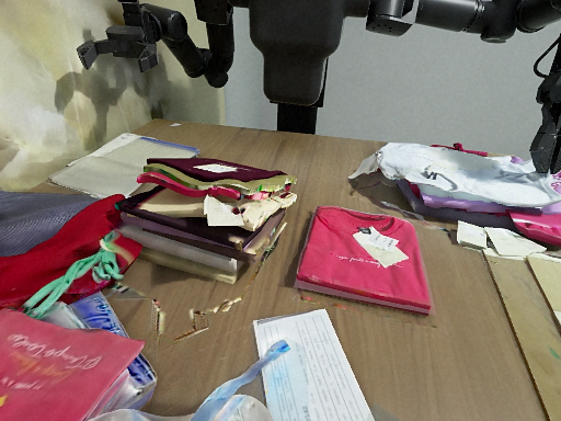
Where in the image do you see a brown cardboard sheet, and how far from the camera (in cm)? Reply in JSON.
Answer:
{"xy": [525, 297], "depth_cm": 49.1}

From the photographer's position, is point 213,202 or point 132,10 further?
point 132,10

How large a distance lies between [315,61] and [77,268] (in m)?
0.783

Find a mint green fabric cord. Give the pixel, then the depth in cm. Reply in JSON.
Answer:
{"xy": [73, 271], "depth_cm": 43.8}

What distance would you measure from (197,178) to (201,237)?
3.64 inches

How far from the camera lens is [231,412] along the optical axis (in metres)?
0.275

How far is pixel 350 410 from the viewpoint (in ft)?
1.133

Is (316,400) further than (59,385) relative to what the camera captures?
Yes

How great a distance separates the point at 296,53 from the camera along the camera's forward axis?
2.942 ft

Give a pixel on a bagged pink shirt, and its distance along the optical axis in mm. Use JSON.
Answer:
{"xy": [396, 275], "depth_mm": 492}

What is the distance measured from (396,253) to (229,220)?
28.5 centimetres

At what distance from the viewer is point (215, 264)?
0.500 m

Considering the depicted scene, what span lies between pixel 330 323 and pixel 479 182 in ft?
1.506

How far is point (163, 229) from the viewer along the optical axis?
51.5 centimetres

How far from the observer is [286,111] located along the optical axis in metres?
1.187

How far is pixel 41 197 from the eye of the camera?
66.9cm

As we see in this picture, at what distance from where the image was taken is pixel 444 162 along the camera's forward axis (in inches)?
29.22

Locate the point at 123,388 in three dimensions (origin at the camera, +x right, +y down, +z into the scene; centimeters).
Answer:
(-16.6, 18.9, 34.2)

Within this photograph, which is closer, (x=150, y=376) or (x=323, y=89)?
(x=150, y=376)

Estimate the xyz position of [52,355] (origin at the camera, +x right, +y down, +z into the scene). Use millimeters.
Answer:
(-250, 159, 353)
